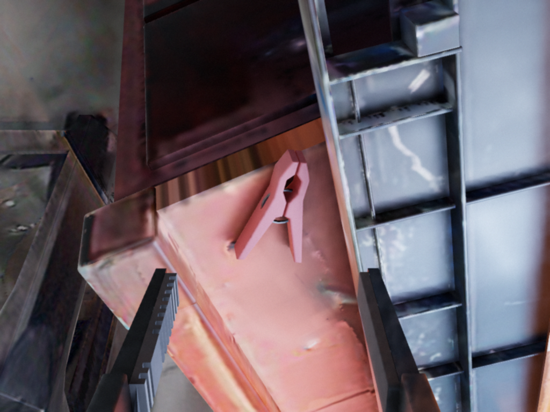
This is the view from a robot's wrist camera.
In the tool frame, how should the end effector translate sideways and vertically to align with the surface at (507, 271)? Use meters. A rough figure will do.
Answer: The in-plane displacement from the gripper axis to the surface at (507, 271) amounts to 0.12 meters to the right and 0.04 meters down.
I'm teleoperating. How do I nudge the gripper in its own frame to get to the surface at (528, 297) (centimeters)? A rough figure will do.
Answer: Go 13 centimeters to the right, 6 centimeters down and 8 centimeters forward.
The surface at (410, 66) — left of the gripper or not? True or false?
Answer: False.
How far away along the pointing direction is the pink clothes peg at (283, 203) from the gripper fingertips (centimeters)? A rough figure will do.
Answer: 5 centimeters ahead.
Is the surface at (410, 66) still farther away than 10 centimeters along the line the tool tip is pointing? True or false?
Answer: False.
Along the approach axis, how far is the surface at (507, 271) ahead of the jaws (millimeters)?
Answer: Roughly 74 millimeters ahead of the tips.
